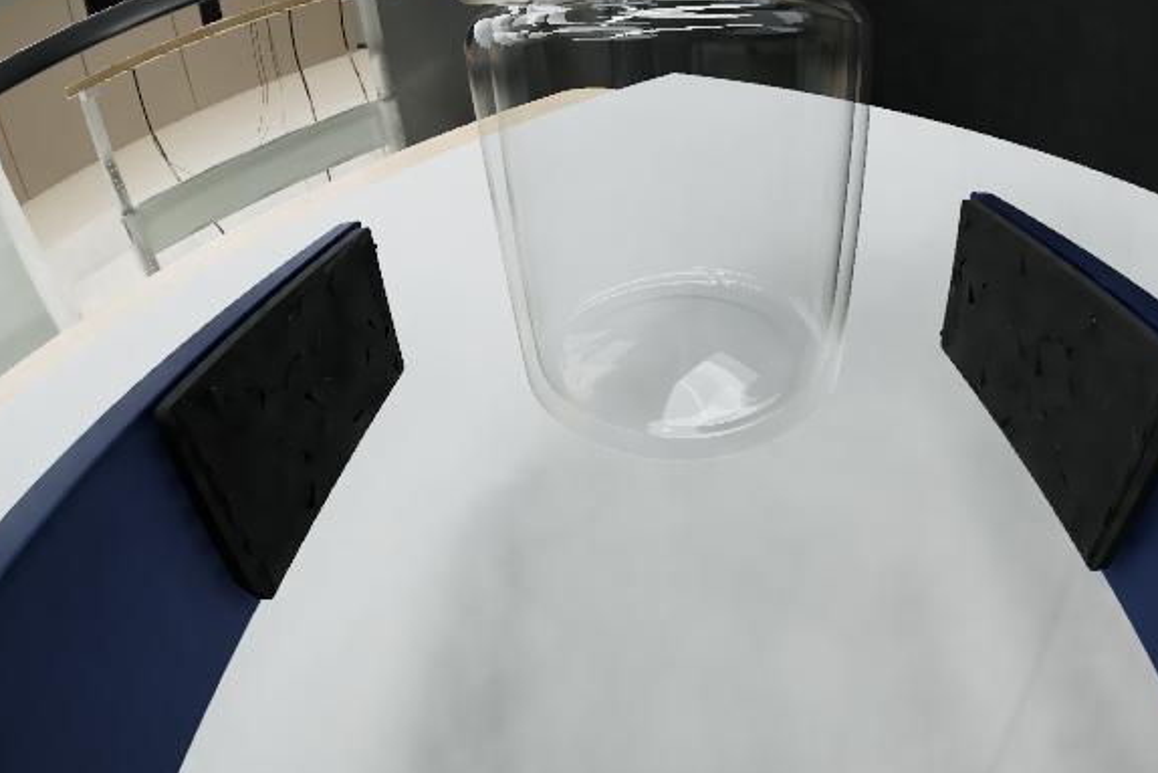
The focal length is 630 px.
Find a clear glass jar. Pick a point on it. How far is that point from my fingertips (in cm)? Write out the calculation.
Where the fingertips would meet: at (669, 279), depth ≈ 9.1 cm
Clear glass jar: at (707, 160), depth ≈ 8.4 cm
Ahead = object depth − fingertip depth = 8.4 − 9.1 = -0.7 cm
Right of the fingertips ≈ 0.5 cm
Down from the fingertips ≈ -1.6 cm
Distance = √(ahead² + right² + down²) = √((-0.7)² + 0.5² + (-1.6)²) = 1.8 cm
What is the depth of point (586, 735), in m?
0.085
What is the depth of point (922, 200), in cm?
21.9
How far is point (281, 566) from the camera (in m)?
0.061
